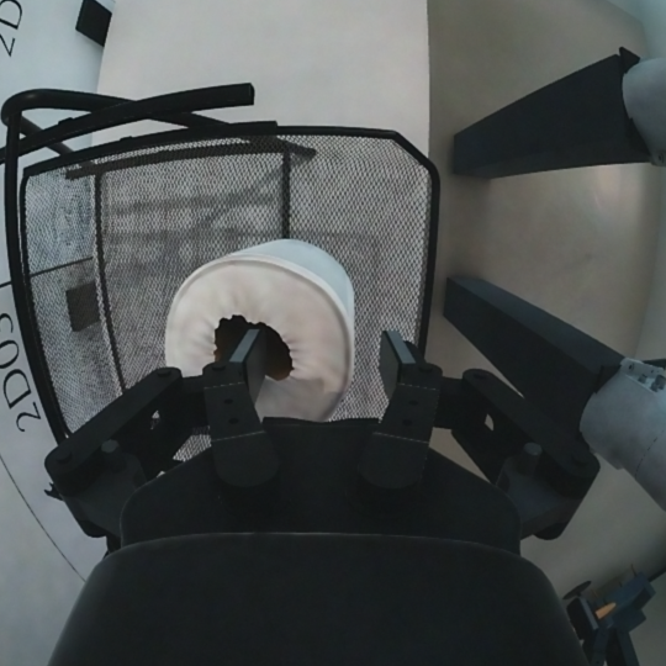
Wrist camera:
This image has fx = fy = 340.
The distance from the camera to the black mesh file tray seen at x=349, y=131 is 18.1 cm.
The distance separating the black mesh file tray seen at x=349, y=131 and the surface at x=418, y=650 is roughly 22.0 cm.
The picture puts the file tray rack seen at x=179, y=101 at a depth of 11.4 cm.
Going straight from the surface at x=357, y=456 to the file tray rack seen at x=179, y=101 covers 15.4 cm.
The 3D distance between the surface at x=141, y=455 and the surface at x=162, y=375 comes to 2.8 cm.
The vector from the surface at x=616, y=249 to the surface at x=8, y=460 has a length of 184.1 cm.
